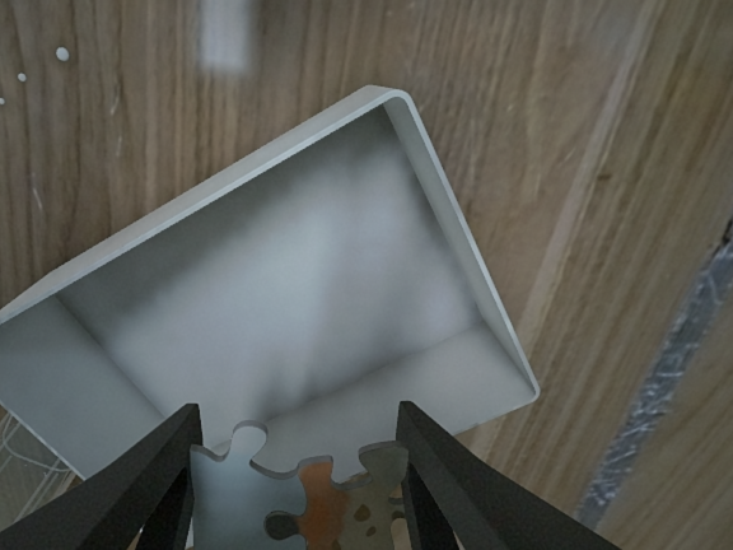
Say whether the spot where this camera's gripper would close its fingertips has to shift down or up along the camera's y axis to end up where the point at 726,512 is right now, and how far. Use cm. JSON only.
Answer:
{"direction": "down", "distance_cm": 10.8}

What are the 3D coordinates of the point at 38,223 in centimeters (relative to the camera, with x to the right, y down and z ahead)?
(-13.8, -2.2, 17.8)

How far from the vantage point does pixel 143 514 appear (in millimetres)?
73

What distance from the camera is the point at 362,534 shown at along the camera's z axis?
0.114 m

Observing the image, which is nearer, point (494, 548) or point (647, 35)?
point (494, 548)

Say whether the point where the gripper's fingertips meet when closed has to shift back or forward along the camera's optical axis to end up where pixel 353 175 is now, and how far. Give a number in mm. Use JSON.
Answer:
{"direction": "forward", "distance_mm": 64}

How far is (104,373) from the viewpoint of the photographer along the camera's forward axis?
0.626 ft

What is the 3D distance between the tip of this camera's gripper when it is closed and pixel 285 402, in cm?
11.2

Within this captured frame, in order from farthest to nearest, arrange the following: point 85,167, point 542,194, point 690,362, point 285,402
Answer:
point 690,362, point 285,402, point 542,194, point 85,167

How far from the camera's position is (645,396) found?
0.250m

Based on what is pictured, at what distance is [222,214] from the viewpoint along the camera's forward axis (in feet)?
0.583

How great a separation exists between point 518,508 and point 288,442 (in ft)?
0.504

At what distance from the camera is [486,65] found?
17.4 cm

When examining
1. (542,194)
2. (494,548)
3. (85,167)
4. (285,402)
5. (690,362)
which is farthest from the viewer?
(690,362)

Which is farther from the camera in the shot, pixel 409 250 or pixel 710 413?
pixel 710 413

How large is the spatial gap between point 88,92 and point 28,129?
2.9 centimetres

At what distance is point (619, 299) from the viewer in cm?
22.3

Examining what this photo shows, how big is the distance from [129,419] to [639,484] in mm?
284

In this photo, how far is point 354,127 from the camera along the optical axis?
0.170 metres

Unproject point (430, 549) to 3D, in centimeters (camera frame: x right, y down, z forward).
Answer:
(1.3, 5.6, 9.4)

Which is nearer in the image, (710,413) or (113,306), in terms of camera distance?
(113,306)

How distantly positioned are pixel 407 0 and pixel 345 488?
159mm

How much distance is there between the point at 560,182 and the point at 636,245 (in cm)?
4.9

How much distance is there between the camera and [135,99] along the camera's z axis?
0.536 ft

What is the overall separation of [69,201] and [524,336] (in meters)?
0.214

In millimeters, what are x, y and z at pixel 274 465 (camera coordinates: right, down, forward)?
(-41, 83, 194)

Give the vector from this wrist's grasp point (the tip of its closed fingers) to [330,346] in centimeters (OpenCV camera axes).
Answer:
(0.0, -0.4, 9.6)
